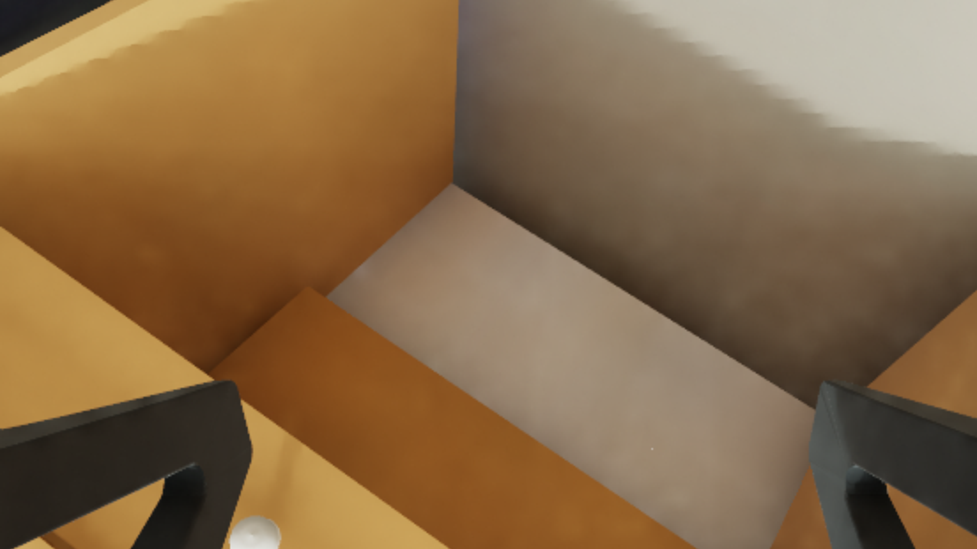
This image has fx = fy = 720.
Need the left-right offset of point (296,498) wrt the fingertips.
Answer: Something like 15.1 centimeters left.
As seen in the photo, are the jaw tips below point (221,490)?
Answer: No.
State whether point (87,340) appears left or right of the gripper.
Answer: I'd say left.
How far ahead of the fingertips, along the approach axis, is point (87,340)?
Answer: 30.1 centimeters more.
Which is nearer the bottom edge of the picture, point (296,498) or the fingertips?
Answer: Point (296,498) is nearer the bottom of the picture than the fingertips.
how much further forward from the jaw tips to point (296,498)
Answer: Something like 23.4 centimeters.
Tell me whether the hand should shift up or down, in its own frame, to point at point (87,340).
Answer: Shift down.
